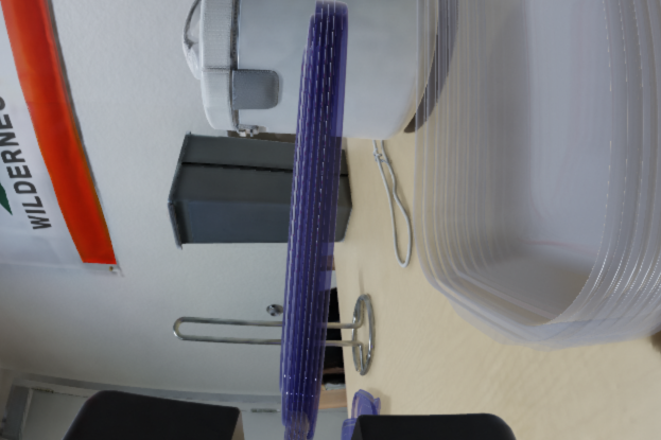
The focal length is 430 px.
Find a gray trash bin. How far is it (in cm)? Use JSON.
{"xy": [232, 187], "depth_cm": 82.2}
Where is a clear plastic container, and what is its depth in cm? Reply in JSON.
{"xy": [572, 187], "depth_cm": 15.5}
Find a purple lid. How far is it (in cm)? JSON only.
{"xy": [328, 212], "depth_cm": 14.0}
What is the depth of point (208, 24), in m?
0.34
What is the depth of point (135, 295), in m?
1.50
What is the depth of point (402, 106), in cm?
40.2
